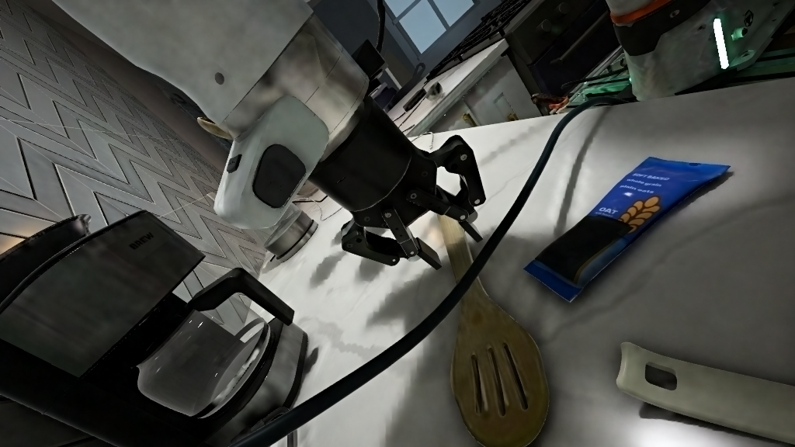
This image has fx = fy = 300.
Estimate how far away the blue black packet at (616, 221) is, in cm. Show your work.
Physical size ~ 13.0 cm
Opposite edges: (544, 283), (688, 162)
Apparent size = sqrt((688 - 544)**2 + (283 - 162)**2) = 188 px
Depth = focal length * physical size / apparent size = 300 * 13.0 / 188 = 20.7 cm
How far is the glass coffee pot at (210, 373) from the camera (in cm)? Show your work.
Physical size ~ 10.9 cm
Opposite edges: (174, 315), (248, 377)
Apparent size = sqrt((248 - 174)**2 + (377 - 315)**2) = 97 px
Depth = focal length * physical size / apparent size = 300 * 10.9 / 97 = 33.7 cm
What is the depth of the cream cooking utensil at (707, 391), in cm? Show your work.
Physical size ~ 2.2 cm
Opposite edges: (700, 419), (714, 368)
Apparent size = sqrt((714 - 700)**2 + (419 - 368)**2) = 53 px
Depth = focal length * physical size / apparent size = 300 * 2.2 / 53 = 12.5 cm
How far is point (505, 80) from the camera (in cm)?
109.4
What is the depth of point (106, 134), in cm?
89.4
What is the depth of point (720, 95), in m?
0.24
